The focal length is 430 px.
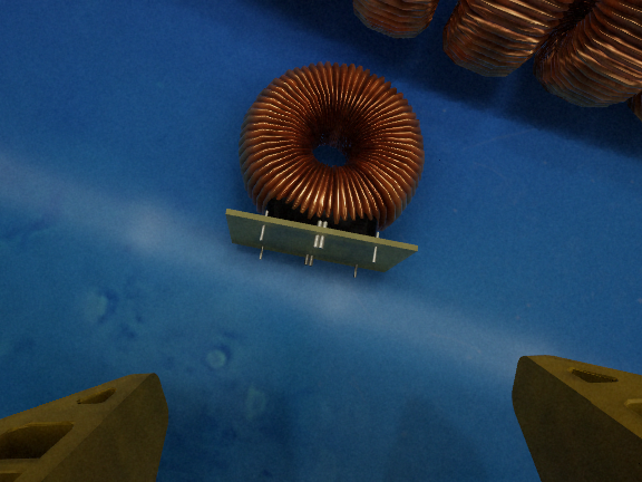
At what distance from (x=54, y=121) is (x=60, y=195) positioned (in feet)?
0.086

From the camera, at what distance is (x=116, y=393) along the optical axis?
79 millimetres

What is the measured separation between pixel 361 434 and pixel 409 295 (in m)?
0.045

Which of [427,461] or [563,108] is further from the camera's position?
[563,108]

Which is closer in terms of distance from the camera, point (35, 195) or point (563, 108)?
point (35, 195)

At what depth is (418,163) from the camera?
0.412ft

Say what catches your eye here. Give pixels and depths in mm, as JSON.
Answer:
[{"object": "finished coil", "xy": [344, 215], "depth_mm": 116}]

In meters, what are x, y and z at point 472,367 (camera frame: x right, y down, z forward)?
(0.047, 0.040, 0.140)

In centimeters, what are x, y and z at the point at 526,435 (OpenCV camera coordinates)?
(4.1, 3.9, 9.1)

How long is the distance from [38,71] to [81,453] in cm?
13.3

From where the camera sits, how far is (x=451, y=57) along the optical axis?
0.481ft

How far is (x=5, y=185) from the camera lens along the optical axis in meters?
0.132

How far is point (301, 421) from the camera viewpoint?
0.130 metres

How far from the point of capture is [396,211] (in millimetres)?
124

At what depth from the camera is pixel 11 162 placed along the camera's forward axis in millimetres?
134

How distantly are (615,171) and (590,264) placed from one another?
3.7cm

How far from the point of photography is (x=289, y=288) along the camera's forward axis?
13.8 cm
